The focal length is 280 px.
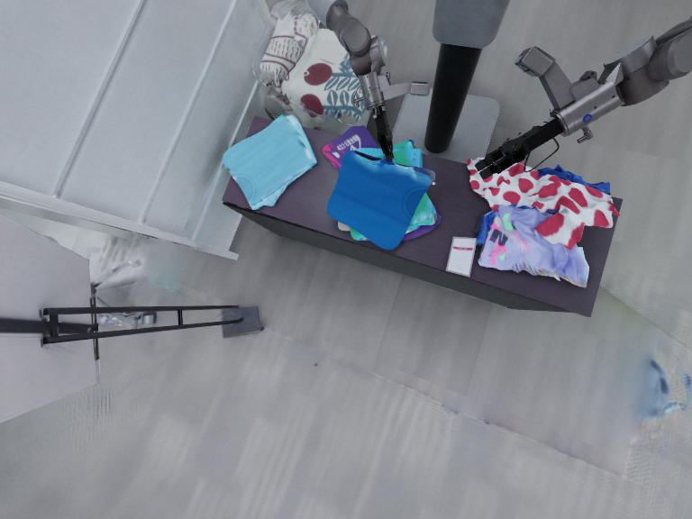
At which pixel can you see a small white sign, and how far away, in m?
[461, 267], 0.949 m

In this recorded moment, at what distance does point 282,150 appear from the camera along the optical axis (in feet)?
3.746

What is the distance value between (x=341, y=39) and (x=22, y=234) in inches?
39.96

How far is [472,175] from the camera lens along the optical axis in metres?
0.991

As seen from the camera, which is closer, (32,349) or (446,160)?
(32,349)

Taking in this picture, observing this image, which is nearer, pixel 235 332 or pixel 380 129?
pixel 380 129

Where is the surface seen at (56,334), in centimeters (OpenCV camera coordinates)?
(-82.4, 21.4, 79.1)

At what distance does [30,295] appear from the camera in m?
0.756

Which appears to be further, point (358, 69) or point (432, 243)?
point (432, 243)

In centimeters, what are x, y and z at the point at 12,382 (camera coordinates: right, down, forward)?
(-77.7, 28.6, 64.7)

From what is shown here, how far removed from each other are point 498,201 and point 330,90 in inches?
38.35

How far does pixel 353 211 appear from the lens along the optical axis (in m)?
0.986

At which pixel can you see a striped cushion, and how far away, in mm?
(285,59), 1367 mm

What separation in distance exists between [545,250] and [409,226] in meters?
0.425

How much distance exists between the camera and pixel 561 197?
0.825 metres

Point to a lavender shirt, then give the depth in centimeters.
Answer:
(513, 236), 88.7 centimeters

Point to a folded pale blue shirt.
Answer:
[270, 150]

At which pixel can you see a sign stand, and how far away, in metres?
(31, 290), 0.766 metres

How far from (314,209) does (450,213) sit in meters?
0.505

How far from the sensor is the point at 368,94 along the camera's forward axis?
28.92 inches

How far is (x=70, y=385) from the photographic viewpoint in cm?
85.8

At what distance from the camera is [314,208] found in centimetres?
109.1
